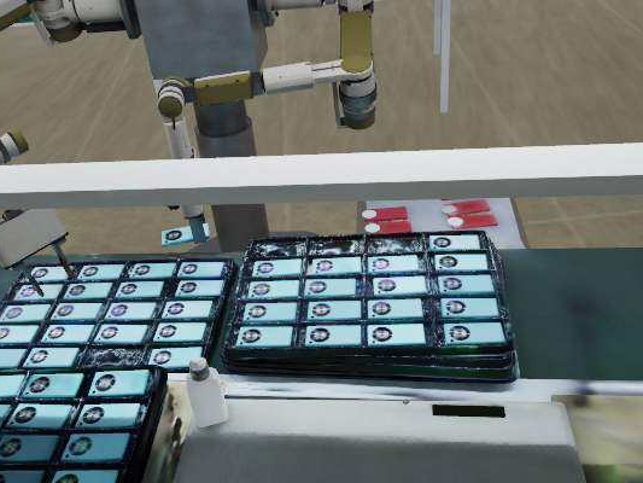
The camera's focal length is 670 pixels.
3D distance between point (601, 163) and point (79, 313): 1.1 m
d(the light blue smartphone at (183, 233), the black tray at (212, 330)): 0.2 m
nearest pick (the light blue smartphone at (183, 233), point (329, 186)): Point (329, 186)
